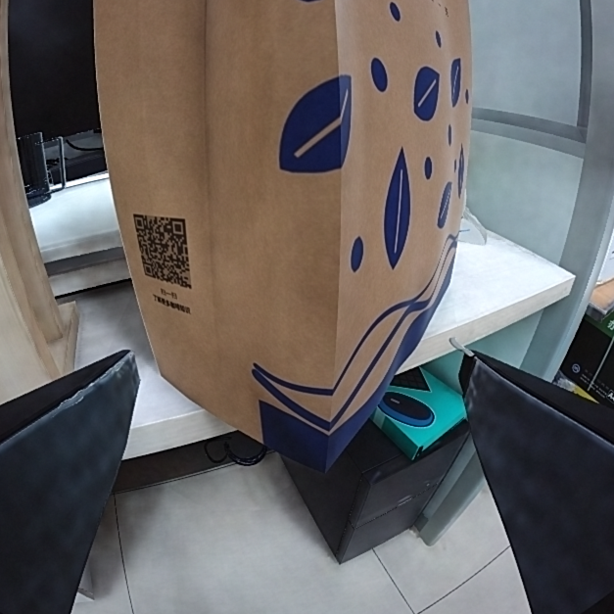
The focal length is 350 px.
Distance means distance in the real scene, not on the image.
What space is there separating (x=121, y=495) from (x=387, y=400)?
2.608 ft

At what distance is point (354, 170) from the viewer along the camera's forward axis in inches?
3.40

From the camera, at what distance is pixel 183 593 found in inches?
23.05

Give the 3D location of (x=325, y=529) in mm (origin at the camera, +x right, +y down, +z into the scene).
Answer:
(51, 520, 706)

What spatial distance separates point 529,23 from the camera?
0.265 meters

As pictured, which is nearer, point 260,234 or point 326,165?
point 326,165

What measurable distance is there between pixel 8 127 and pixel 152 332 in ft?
0.483

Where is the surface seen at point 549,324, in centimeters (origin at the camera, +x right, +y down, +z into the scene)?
(30.9, 2.2, 37.1)

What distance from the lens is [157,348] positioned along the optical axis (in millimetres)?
172

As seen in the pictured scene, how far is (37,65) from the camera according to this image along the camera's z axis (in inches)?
13.54

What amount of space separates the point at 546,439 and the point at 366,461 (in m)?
0.485

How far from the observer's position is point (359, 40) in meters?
0.082

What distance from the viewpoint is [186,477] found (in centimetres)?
87.5

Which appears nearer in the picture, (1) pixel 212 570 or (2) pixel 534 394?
(2) pixel 534 394

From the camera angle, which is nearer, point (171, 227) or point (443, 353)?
point (171, 227)

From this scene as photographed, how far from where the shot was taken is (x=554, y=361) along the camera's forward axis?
1.224 feet

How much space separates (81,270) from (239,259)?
0.736 feet
